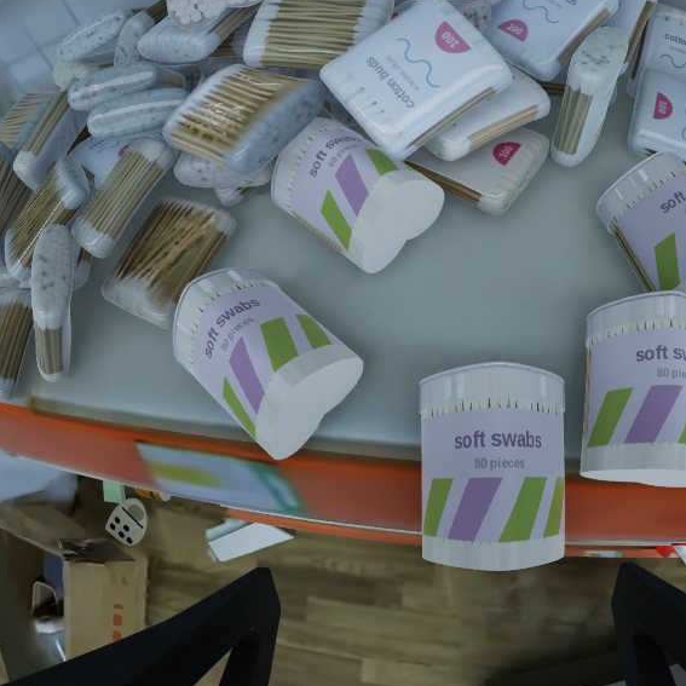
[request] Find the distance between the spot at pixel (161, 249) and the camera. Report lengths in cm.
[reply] approx. 26.4 centimeters
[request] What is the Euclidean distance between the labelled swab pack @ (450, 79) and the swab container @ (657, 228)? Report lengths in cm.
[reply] approx. 12.3 centimeters
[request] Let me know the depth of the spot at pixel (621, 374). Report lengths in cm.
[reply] approx. 17.1 centimeters
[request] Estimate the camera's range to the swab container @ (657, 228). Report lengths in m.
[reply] approx. 0.192 meters
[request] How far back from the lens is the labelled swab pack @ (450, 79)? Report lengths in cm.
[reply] approx. 20.0 centimeters
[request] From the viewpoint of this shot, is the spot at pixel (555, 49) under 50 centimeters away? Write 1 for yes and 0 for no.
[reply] 1
